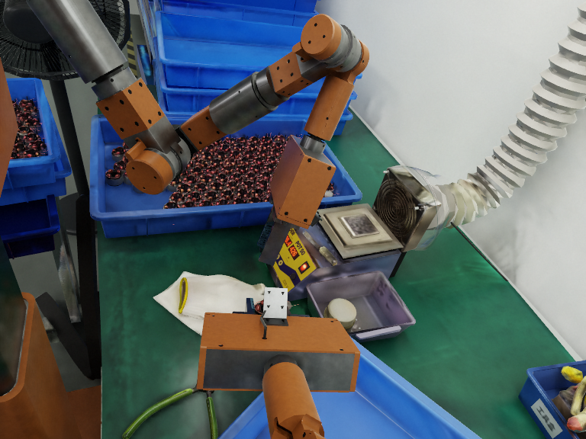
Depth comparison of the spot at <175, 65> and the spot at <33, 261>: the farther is the spot at <33, 261>.
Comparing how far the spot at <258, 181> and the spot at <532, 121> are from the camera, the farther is the spot at <258, 181>.
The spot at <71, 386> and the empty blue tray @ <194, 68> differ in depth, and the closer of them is the empty blue tray @ <194, 68>.
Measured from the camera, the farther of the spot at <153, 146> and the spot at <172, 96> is the spot at <172, 96>.
